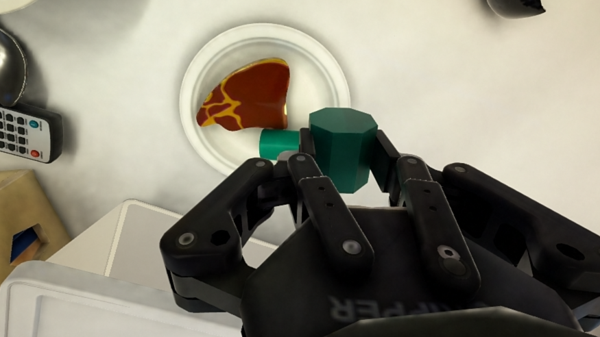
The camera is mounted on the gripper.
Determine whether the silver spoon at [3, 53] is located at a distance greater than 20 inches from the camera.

nope

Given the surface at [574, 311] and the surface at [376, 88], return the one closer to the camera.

the surface at [574, 311]

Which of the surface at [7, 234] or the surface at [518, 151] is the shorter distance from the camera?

the surface at [7, 234]

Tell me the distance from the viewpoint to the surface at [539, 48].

9 inches

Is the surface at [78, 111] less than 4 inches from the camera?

nope

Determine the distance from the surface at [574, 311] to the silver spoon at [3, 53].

15 inches

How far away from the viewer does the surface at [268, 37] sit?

8 inches

